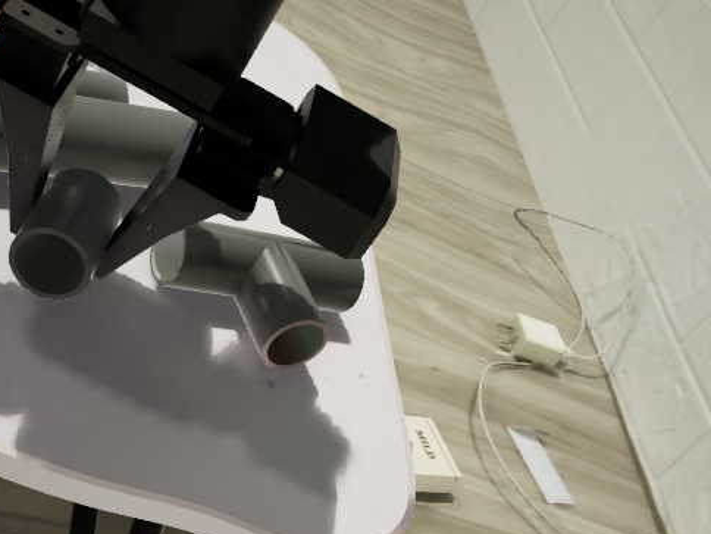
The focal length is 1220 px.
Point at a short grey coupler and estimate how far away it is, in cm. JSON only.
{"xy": [81, 222], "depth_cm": 43.8}
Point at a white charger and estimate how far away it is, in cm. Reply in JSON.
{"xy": [535, 350], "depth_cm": 116.7}
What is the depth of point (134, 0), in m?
0.375
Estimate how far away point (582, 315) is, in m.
1.267
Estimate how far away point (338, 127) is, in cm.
41.5
